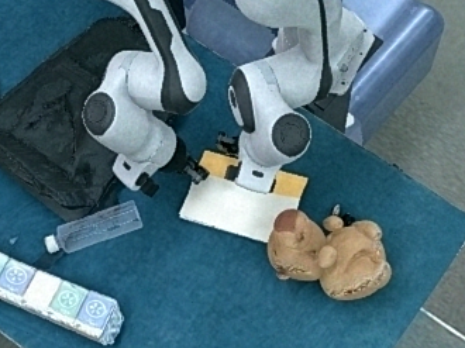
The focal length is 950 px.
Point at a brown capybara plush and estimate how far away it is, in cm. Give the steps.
Location: (292, 240)
Edges: (267, 246), (390, 266)
Span in pixels = sqrt((390 - 267)^2 + (266 - 246)^2) = 125 px
Real span ≈ 22.7 cm
Depth = focal length * real span / span in pixels = 950 * 22.7 / 125 = 172.5 cm
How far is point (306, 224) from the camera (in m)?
1.715
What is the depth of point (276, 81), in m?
1.578
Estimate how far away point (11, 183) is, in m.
1.883
